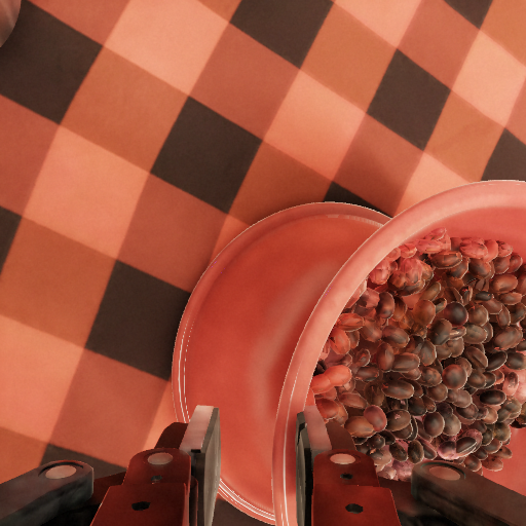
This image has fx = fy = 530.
In the direction the gripper is pointing, how far off is the coffee bean at (376, 416)? (Unit: metres) A rough figure will do.
about 0.02 m
In order to align with the coffee bean at (376, 416), should the arm translate left or right?
right
